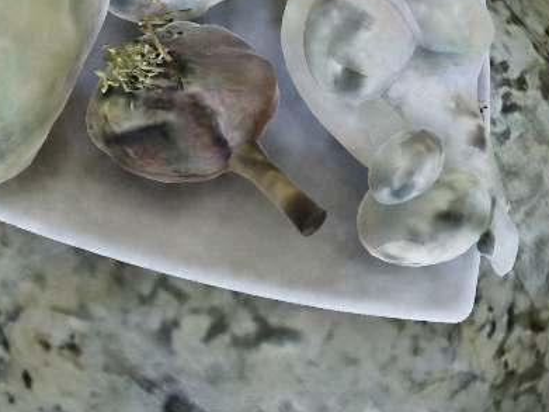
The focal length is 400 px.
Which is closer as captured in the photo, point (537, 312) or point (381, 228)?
point (381, 228)

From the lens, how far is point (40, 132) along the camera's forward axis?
6.6cm

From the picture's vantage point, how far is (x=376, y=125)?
0.082 m

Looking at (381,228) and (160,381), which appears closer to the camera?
(381,228)

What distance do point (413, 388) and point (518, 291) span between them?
0.173 ft

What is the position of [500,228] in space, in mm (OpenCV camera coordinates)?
(42, 5, 67)

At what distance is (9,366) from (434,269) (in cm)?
12.6

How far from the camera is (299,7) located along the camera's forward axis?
0.296ft

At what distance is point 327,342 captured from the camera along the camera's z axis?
0.115 metres

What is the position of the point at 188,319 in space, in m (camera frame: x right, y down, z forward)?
(-0.024, 0.033, 0.110)

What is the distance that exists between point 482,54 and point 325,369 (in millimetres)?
95

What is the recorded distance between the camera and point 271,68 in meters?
0.080

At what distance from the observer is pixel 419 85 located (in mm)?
76

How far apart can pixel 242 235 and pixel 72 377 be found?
0.227ft

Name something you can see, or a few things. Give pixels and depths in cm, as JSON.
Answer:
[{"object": "white garlic bulb", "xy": [358, 42], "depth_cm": 7.5}]

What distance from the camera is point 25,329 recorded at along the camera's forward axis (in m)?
0.102

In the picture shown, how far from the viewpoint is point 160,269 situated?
0.277 ft

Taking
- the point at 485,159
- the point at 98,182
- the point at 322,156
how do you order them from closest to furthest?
the point at 485,159
the point at 98,182
the point at 322,156
